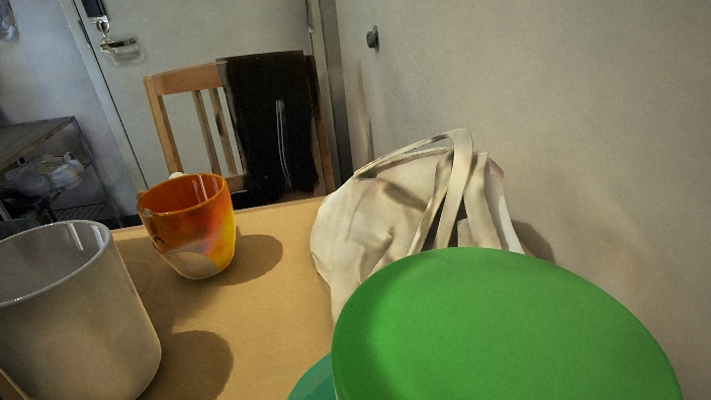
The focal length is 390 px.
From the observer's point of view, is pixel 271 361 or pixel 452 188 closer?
pixel 452 188

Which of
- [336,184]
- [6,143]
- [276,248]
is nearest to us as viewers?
[276,248]

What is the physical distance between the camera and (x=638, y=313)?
278 mm

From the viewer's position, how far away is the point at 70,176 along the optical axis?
4.900 ft

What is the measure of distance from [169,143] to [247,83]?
0.266m

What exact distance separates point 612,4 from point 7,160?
5.393 feet

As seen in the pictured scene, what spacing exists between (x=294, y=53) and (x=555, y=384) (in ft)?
3.536

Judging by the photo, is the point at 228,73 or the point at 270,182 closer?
the point at 228,73

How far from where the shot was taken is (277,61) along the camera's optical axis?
3.412ft

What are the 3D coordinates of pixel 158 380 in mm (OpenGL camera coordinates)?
(-155, -142, -308)

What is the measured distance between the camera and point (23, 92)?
1630 mm

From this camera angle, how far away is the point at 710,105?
0.674ft

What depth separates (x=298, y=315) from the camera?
35.5cm

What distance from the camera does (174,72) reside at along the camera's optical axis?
3.340ft

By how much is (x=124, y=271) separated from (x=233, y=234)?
0.458 ft

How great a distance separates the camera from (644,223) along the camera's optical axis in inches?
10.22

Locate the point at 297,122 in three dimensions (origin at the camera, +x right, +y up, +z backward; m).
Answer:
(-0.160, 0.217, -1.078)
